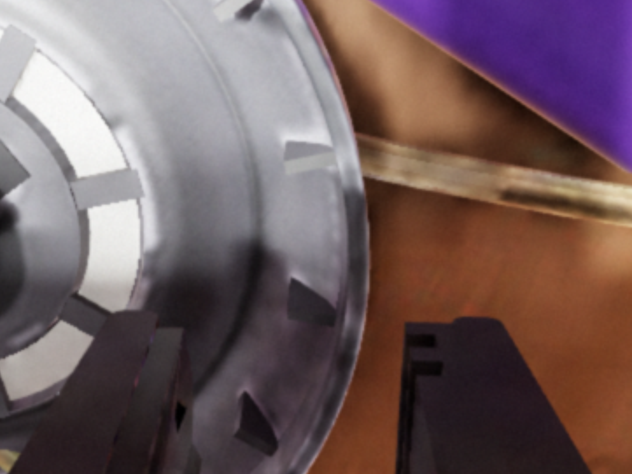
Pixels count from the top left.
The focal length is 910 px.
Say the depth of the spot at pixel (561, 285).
11.7 centimetres, roughly.
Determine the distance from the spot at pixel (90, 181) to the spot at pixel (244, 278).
Around 2.2 centimetres, point to point.
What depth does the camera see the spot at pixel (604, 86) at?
I'd say 9.3 centimetres.
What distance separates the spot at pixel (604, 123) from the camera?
Roughly 9.6 centimetres.
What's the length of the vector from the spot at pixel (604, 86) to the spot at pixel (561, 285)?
Best guess: 3.2 centimetres.
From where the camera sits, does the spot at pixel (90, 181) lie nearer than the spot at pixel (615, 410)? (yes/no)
yes
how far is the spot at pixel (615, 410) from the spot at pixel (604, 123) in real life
It comes to 4.6 centimetres.
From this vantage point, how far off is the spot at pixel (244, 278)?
11.1 centimetres, roughly.
